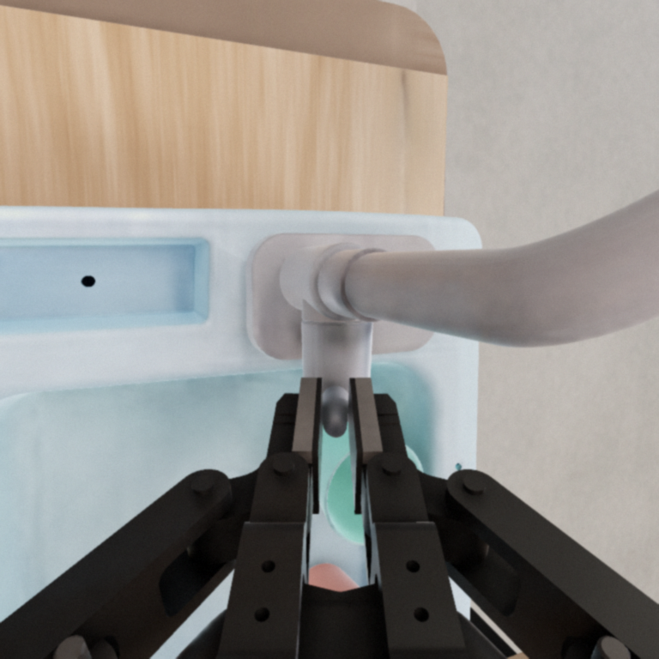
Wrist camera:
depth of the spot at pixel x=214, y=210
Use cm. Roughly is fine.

Estimated at 20 cm.

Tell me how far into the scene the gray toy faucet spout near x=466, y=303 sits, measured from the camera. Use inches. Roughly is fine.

The gray toy faucet spout near x=466, y=303 sits about 4 in away.

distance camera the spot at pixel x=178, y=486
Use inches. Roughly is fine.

The camera is 5 in from the spot at pixel x=178, y=486.

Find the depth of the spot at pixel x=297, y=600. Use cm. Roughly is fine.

It's roughly 8 cm from the lens.

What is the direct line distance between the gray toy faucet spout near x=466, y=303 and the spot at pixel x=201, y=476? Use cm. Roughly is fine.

About 7 cm.

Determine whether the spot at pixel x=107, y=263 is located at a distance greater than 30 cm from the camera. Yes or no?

no

